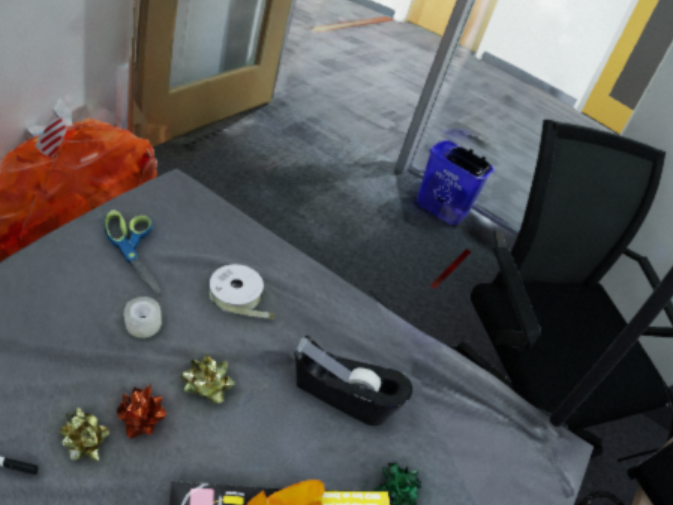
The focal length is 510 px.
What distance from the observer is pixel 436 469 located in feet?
2.047

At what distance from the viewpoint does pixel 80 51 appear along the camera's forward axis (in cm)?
182.4

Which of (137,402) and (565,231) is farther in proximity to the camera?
(565,231)

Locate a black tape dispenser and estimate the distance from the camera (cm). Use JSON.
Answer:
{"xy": [330, 372], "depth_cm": 65.6}

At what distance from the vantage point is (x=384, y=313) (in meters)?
0.820

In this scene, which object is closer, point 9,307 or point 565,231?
point 9,307

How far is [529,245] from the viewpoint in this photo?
124.0 cm

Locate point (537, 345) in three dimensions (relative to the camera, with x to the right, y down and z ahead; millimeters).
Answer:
(504, 233, 1209)

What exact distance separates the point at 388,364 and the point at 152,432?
0.354 m

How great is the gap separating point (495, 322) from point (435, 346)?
0.533 meters

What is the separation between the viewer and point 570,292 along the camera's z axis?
140.2cm

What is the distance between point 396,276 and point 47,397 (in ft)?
5.032

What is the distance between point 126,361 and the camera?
65.3 cm

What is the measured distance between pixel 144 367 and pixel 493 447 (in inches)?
19.62

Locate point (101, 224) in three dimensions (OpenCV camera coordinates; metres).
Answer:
(-0.412, -0.054, 0.836)

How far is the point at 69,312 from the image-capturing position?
0.688 m

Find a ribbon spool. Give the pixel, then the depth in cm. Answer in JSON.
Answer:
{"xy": [234, 291], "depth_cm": 76.1}

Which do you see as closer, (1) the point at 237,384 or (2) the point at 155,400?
(2) the point at 155,400

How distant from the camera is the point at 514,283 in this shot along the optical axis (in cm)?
113.1
